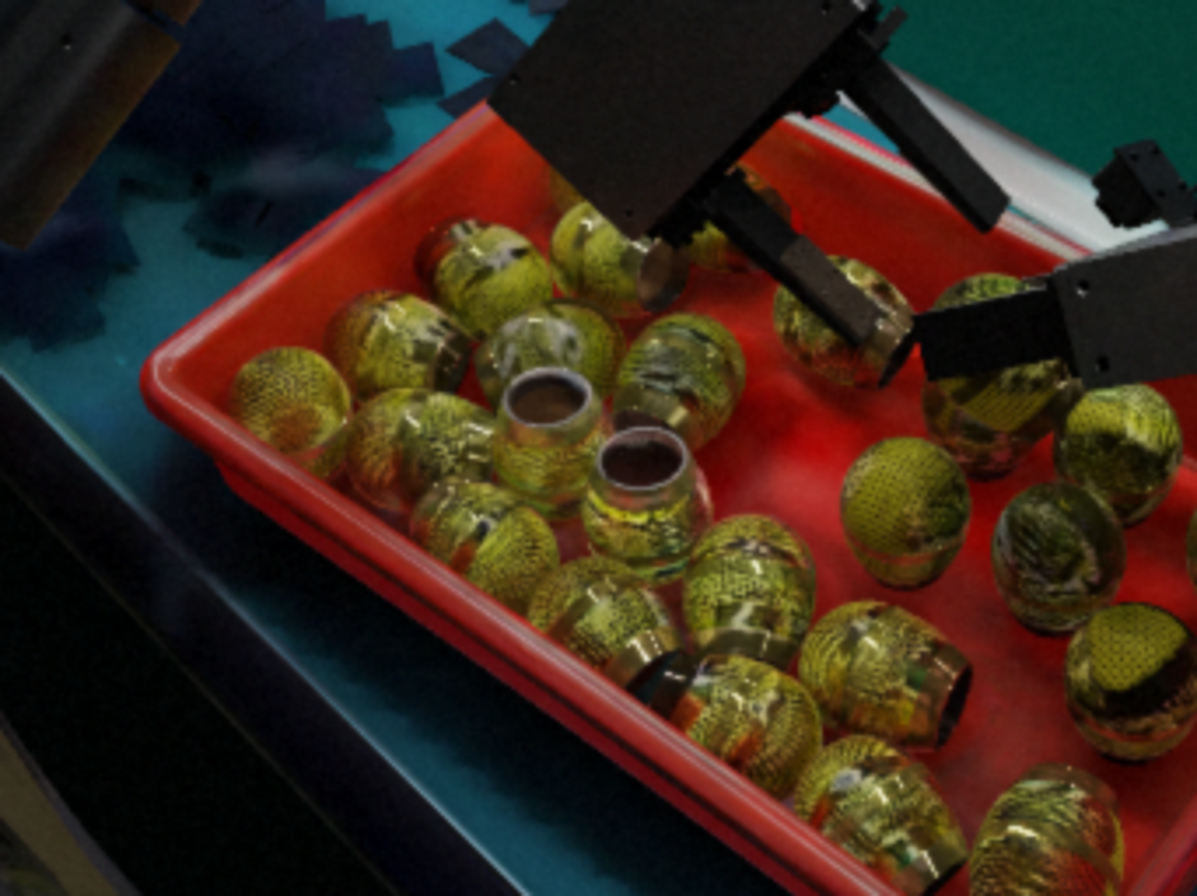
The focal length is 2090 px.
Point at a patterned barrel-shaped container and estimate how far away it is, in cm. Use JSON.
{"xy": [859, 666], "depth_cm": 79.8}
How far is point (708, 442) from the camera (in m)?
0.945
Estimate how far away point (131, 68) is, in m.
0.738
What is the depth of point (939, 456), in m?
0.856
